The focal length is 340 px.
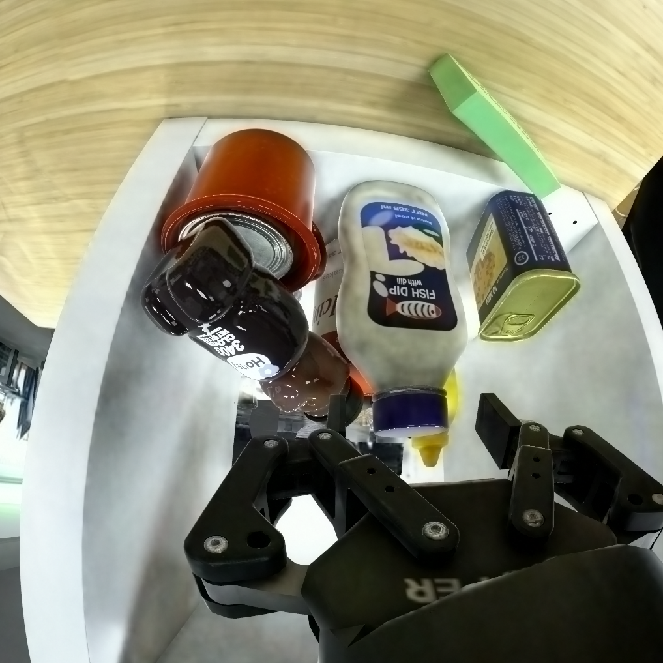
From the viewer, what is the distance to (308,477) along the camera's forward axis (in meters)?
0.115

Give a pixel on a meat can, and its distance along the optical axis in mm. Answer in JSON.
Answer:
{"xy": [511, 239], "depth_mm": 201}

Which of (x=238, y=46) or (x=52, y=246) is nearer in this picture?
(x=238, y=46)

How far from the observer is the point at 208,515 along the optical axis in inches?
2.86

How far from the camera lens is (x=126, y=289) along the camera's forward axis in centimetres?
14.0

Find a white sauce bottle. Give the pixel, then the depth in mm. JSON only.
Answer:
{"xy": [392, 222], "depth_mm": 206}

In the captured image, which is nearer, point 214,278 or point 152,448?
point 214,278

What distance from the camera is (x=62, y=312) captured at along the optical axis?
0.130 meters

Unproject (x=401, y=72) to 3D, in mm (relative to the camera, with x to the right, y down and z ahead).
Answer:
(46, -172, 176)

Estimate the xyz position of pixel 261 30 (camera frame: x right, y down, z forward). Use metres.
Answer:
(-0.044, -0.187, 0.150)

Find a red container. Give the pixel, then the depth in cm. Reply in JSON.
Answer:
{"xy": [231, 168], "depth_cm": 16.2}

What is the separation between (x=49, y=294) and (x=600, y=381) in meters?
0.751

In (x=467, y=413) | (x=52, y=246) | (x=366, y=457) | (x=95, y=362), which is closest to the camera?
(x=366, y=457)

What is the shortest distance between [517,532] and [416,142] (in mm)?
249

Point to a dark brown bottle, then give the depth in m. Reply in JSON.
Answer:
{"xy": [306, 370], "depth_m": 0.182}

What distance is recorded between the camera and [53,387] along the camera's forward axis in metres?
0.115

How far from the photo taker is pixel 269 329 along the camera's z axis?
156 mm

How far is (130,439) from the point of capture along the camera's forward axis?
5.77 inches

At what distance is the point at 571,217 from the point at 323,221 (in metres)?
0.215

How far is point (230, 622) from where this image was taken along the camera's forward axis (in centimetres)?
21.1

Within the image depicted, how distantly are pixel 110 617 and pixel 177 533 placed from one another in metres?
0.118
